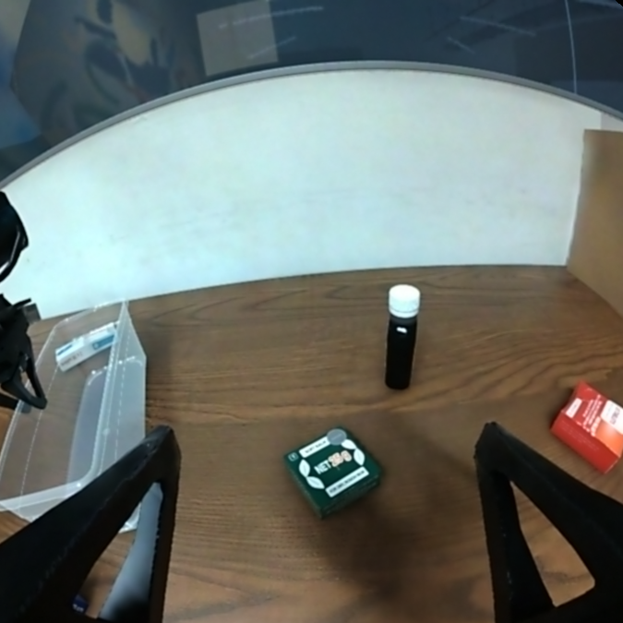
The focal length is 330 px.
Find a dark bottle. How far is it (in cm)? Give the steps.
Pixel: (402, 363)
Endpoints: (385, 350), (415, 352)
Apparent span = sqrt((415 - 385)^2 + (352 - 350)^2) = 30 px
True span: about 3.1 cm
Depth = focal length * true span / apparent span = 330 * 3.1 / 30 = 34.1 cm
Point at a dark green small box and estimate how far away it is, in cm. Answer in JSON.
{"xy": [337, 468], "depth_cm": 26.0}
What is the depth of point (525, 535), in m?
0.200
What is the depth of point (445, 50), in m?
0.350
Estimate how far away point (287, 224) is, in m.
0.552
